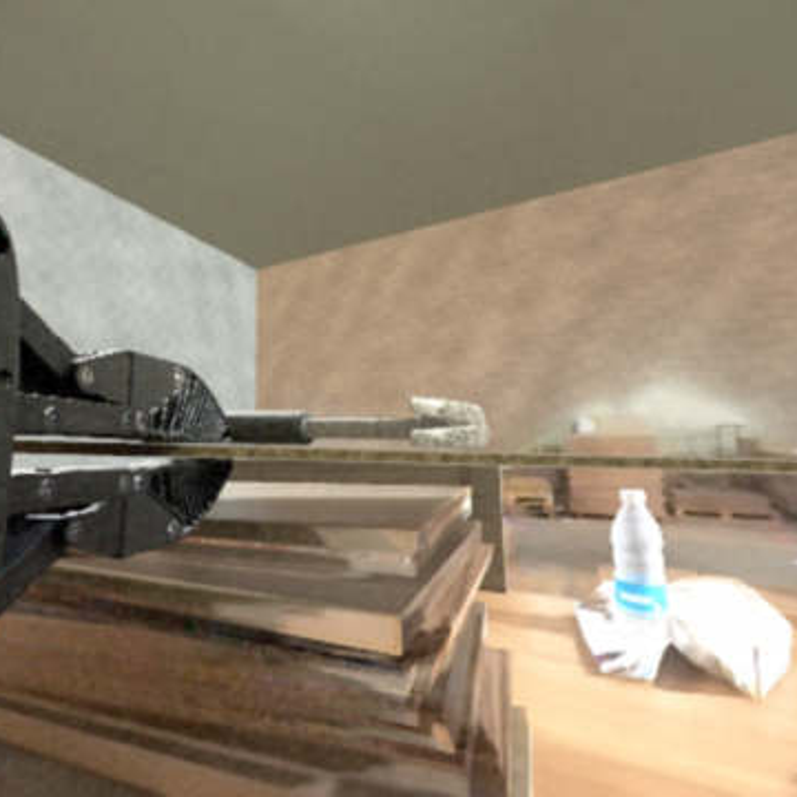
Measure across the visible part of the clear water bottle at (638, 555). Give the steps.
Physical size ≈ 16.0 cm
Opposite edges: (634, 502), (643, 619)
Apparent size = sqrt((643 - 634)^2 + (619 - 502)^2) = 117 px
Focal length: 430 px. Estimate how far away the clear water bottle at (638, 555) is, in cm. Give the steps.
Distance from the camera = focal length * physical size / apparent size = 430 * 16.0 / 117 = 58.8 cm
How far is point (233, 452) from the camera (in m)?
0.16
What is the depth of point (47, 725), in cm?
33.2
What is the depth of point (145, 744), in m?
0.30
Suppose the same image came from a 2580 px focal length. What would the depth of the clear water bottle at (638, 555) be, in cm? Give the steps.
Distance from the camera = focal length * physical size / apparent size = 2580 * 16.0 / 117 = 352.8 cm
